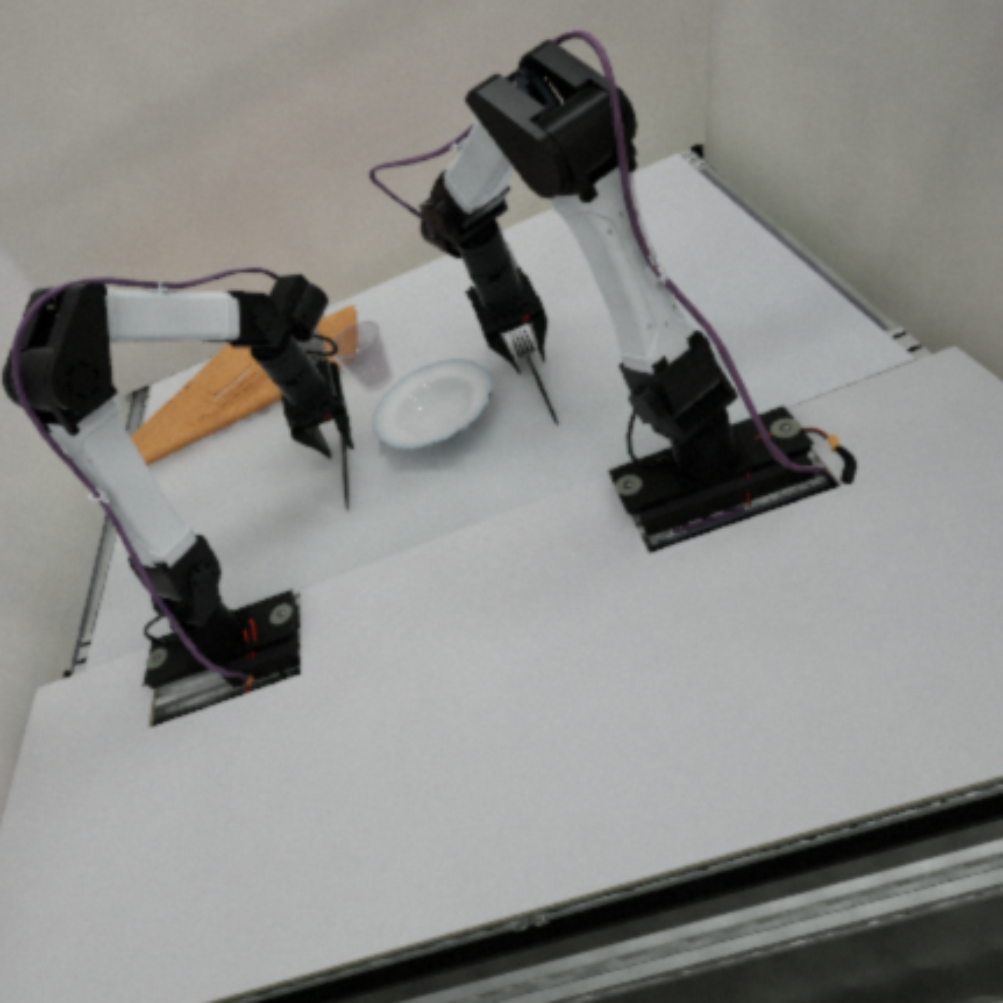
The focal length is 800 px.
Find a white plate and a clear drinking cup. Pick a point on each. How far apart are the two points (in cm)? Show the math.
White plate: at (401, 410), depth ≈ 115.9 cm
Clear drinking cup: at (371, 364), depth ≈ 121.4 cm
Gap in the image plane ≈ 8.7 cm
Depth gap = 121.4 − 115.9 = 5.5 cm
Distance = √(gap in the image plane² + depth gap²) = √(8.7² + 5.5²) = 10.3 cm
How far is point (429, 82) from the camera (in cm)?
133.4
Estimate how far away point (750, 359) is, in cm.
98.0
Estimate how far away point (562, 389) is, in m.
1.08
